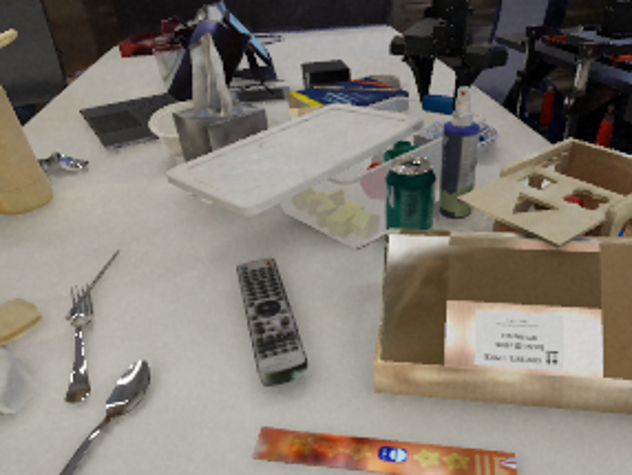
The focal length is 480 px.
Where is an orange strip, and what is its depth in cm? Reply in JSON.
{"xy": [425, 465], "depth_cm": 39.5}
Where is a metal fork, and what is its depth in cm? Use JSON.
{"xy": [82, 392], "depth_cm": 47.5}
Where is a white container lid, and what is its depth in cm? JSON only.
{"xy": [215, 173], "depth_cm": 63.3}
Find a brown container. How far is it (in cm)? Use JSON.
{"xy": [555, 317], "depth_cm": 42.9}
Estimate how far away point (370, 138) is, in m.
0.679
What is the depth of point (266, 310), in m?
0.537
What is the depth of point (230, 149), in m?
0.698
